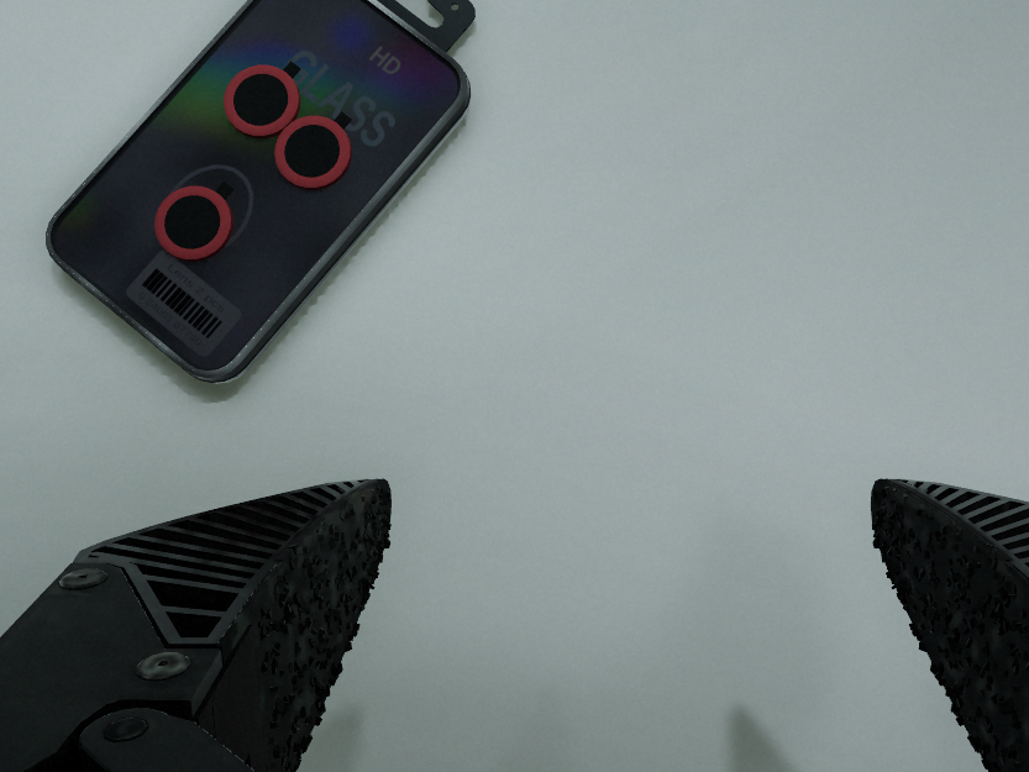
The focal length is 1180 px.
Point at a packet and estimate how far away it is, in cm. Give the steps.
Location: (161, 209)
Edge pixels: (186, 66), (372, 226)
Apparent size = sqrt((372 - 186)^2 + (226 - 66)^2) = 245 px
Physical size ≈ 5.6 cm
Depth = focal length * physical size / apparent size = 1180 * 5.6 / 245 = 27.0 cm
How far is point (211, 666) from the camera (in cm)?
11.9
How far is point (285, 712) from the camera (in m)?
0.144
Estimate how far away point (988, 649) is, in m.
0.149
